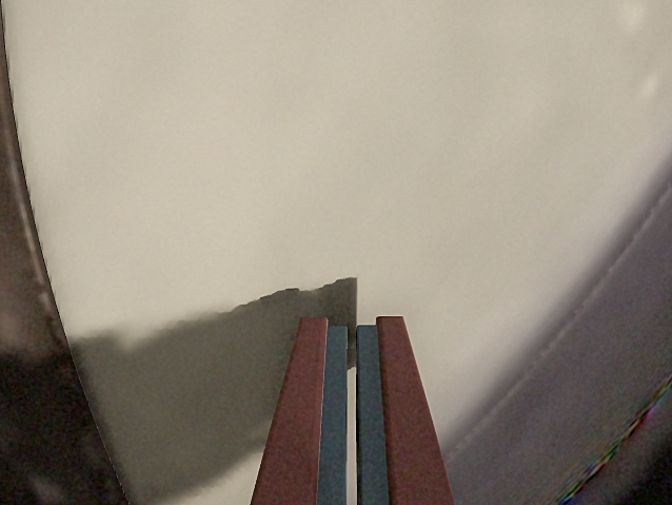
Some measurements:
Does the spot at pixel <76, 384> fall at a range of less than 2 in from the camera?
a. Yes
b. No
b.
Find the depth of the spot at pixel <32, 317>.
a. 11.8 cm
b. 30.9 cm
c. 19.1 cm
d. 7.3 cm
d.
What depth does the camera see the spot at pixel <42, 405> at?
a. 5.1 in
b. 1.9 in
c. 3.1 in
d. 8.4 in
c.
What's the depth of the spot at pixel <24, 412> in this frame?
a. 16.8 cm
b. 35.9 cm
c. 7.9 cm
c.
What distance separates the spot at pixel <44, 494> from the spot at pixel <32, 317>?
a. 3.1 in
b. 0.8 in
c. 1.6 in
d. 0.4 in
c.
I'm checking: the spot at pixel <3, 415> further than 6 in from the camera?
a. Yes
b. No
b.
